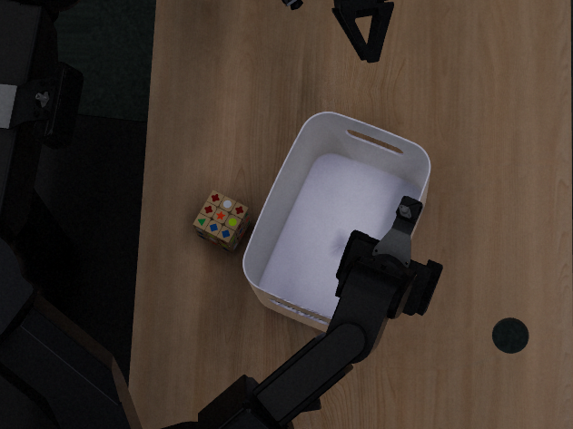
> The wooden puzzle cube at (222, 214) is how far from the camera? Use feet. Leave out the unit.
7.4
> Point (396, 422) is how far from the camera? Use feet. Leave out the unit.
7.3
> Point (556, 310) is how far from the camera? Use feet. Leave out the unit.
7.4
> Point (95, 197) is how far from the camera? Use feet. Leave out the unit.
9.1
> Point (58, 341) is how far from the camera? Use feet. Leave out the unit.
6.2
